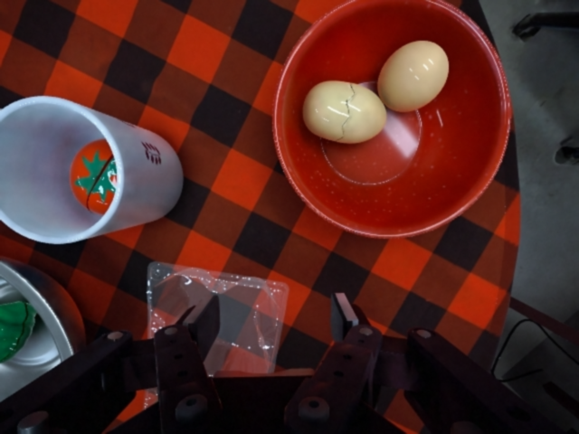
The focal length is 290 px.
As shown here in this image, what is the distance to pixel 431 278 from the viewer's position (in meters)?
0.271

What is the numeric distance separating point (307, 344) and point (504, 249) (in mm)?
201

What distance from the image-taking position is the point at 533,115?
96.6 cm

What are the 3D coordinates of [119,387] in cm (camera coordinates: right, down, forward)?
(-6.0, 6.1, 10.4)

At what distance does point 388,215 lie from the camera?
234 millimetres

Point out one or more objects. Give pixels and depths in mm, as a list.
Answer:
- egg (373, 119): 213 mm

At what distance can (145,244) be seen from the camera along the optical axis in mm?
266

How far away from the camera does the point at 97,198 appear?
20.8 cm

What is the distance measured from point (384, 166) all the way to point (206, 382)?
0.228m

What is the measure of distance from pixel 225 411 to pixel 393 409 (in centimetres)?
28.0

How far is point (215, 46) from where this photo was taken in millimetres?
246

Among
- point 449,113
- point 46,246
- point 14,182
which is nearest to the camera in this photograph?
point 14,182

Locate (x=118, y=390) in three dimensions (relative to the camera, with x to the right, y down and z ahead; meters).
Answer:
(-0.061, 0.062, 0.104)

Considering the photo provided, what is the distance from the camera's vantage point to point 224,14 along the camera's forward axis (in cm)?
24.3

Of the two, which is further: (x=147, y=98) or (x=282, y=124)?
(x=147, y=98)

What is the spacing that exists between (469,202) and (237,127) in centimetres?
19.0

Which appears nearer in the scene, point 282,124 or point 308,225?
point 282,124

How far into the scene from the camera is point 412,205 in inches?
9.31
